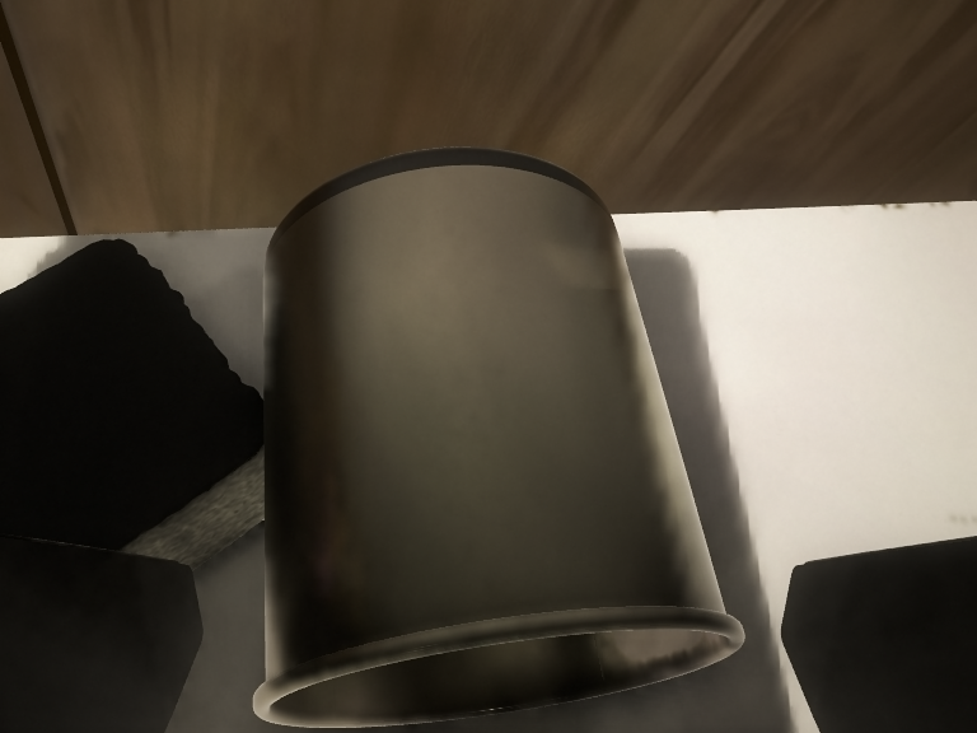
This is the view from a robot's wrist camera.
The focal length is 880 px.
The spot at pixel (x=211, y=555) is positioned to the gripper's left.
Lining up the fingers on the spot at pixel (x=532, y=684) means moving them 0.7 cm to the right and 3.9 cm down.
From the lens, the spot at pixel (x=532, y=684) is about 14.8 cm away.
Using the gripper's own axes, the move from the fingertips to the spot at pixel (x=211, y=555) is 5.0 cm to the left, 2.4 cm down and 3.9 cm forward.
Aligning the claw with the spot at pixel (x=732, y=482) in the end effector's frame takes 4.5 cm to the right and 1.8 cm down.
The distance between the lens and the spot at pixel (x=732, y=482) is 16.6 cm.
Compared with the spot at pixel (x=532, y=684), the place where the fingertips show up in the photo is higher.
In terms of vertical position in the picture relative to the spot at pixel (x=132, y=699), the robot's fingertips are further up.
